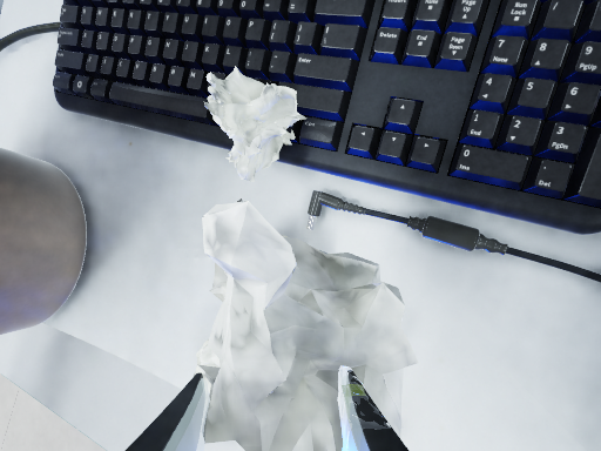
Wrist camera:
### which is nearer, the spot at <511, 280> or the spot at <53, 228>
the spot at <511, 280>

### Estimate how far from the lens the white paper ball at <254, 134> is. Give it in centimeters.
20 centimetres

### Does the spot at <18, 347> appear closer to the camera than the spot at <437, 410> in this picture? Return a boolean.
false

### Between the spot at <69, 32> and the spot at <525, 52>, which is further from where the shot was taken?
the spot at <69, 32>

### what depth is the spot at <175, 391> at
Give it in centimeters.
33 centimetres

